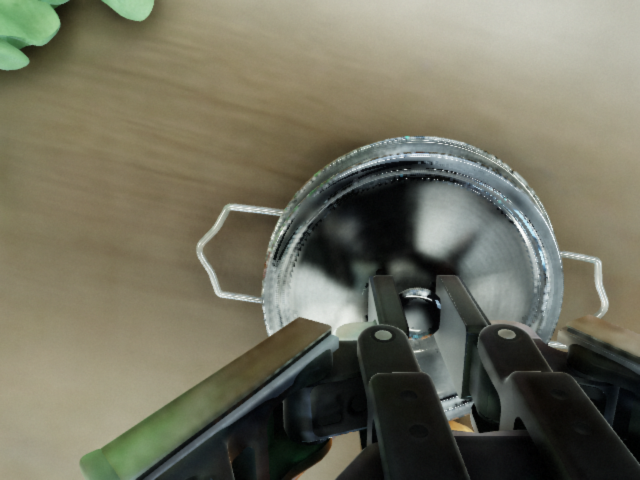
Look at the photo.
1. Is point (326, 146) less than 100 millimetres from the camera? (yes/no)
no
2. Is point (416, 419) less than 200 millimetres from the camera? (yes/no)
yes
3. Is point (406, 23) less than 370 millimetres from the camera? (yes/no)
yes
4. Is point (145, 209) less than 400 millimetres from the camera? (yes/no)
yes
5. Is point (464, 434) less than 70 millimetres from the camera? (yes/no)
no
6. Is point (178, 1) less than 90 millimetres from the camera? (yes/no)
no
